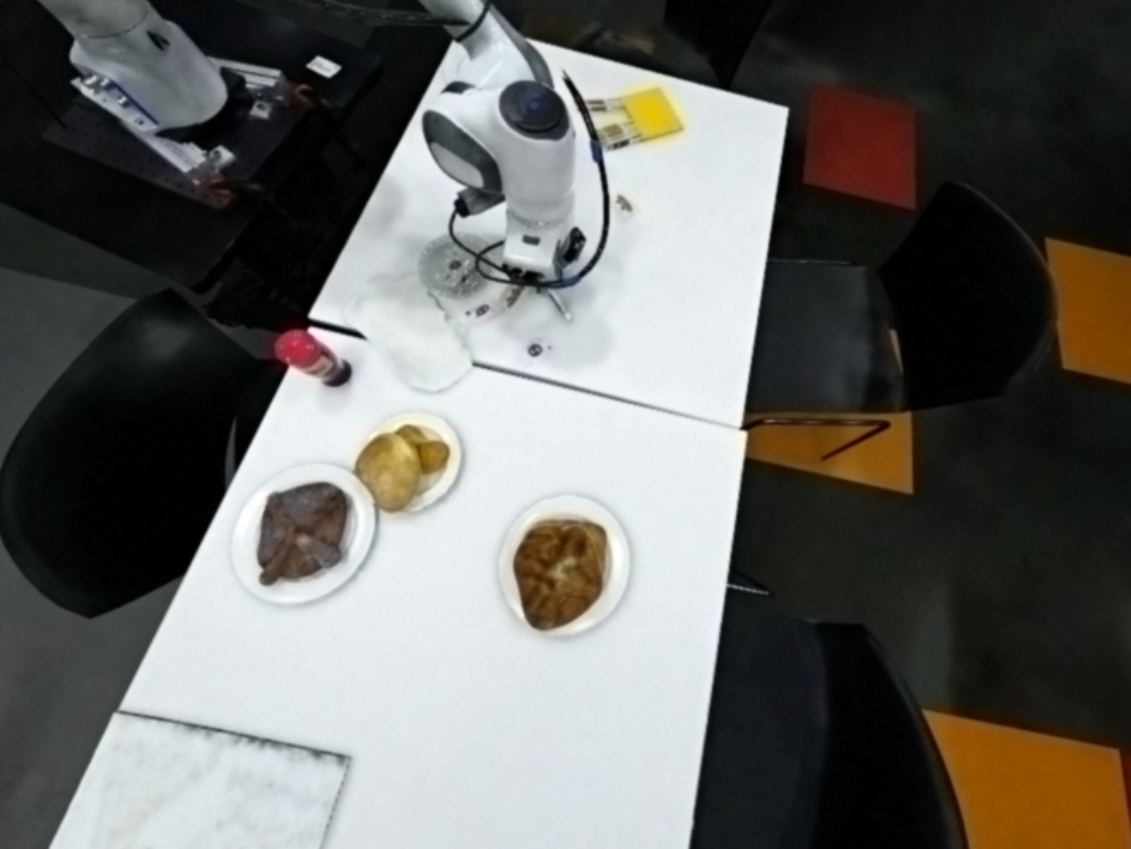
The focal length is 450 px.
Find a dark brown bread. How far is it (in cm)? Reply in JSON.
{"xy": [294, 545], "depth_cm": 60.4}
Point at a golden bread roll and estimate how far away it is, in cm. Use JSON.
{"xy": [388, 478], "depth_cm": 61.1}
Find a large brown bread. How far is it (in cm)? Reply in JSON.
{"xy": [549, 578], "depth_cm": 56.8}
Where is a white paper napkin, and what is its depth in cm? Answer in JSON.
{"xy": [405, 340], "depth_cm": 74.9}
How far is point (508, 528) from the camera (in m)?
0.673
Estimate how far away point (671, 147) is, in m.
0.942
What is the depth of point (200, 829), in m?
0.529
